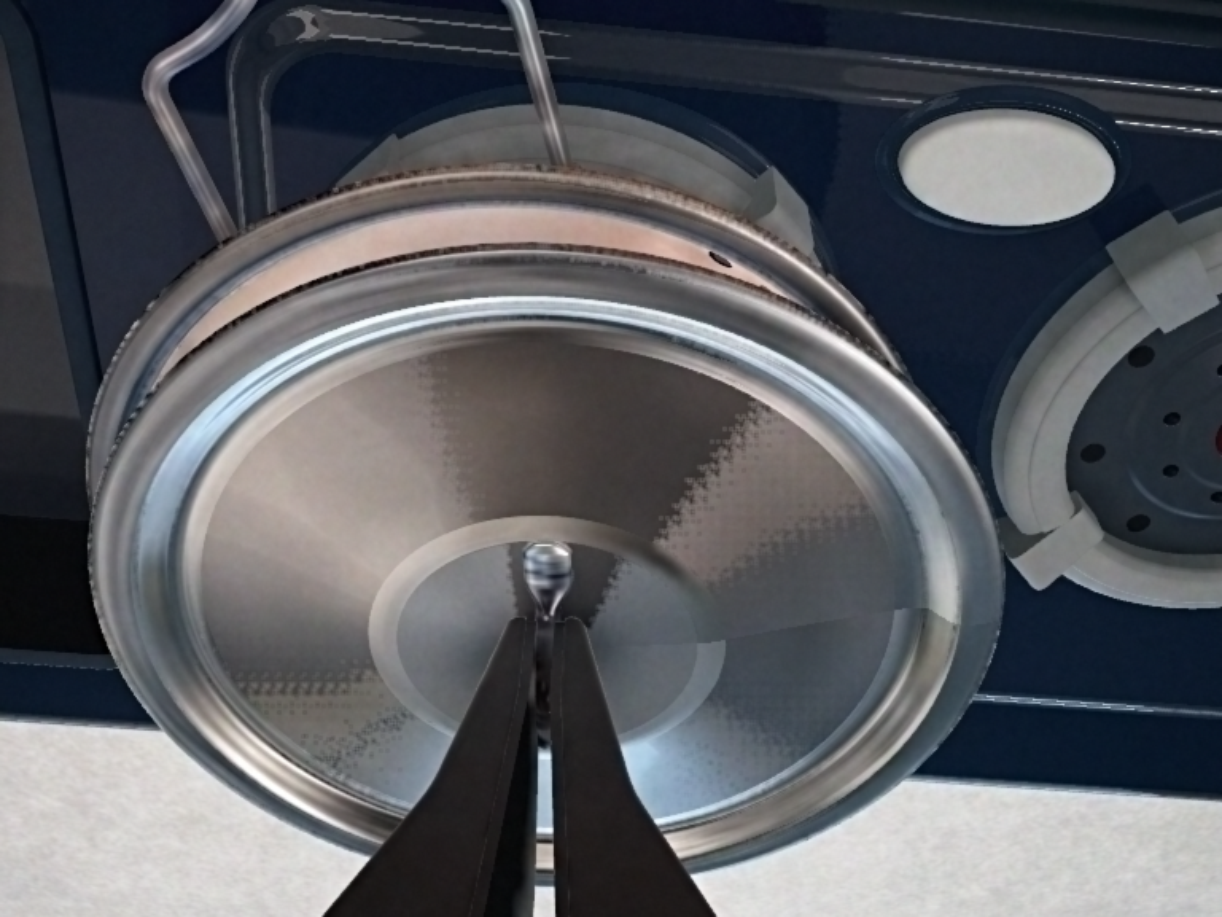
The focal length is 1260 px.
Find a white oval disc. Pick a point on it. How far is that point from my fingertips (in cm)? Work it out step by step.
Where the fingertips would meet: pixel (550, 664), depth ≈ 13.6 cm
White oval disc: pixel (941, 172), depth ≈ 16.9 cm
Forward = object depth - fingertip depth = 16.9 - 13.6 = 3.3 cm
Right of the fingertips ≈ 5.1 cm
Down from the fingertips ≈ -6.1 cm
Distance = sqrt(forward^2 + right^2 + down^2) = sqrt(3.3^2 + 5.1^2 + (-6.1)^2) = 8.6 cm
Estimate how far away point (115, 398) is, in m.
0.14
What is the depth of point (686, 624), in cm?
13.7
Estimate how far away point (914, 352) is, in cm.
19.3
